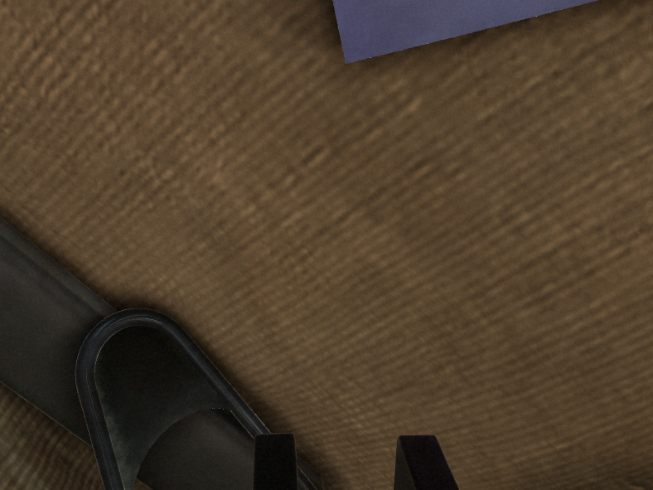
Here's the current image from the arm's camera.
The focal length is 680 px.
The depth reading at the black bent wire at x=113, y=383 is 233mm.
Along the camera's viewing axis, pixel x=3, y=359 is 238mm out.
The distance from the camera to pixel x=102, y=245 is 237mm.
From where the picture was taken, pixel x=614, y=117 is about 190mm away.
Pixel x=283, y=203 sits 212mm from the camera.
